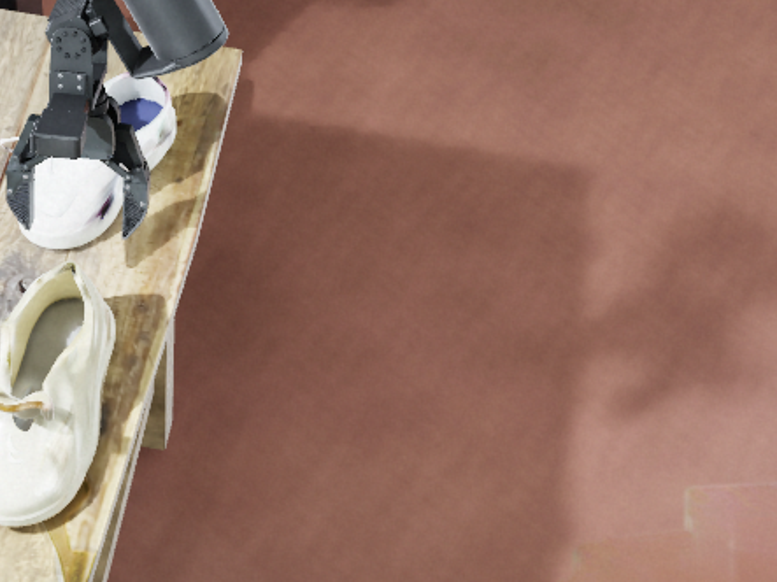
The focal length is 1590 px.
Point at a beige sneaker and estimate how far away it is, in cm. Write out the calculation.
Pixel: (62, 446)
Edge pixels: (22, 525), (66, 261)
Size in the image = √((66 - 22)² + (525 - 261)²) = 268 px
Physical size ≈ 27.6 cm
Distance from the camera = focal length · physical size / size in the image = 1590 · 27.6 / 268 = 163.7 cm
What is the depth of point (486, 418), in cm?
277.3
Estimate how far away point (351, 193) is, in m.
3.043
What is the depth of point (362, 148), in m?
3.118
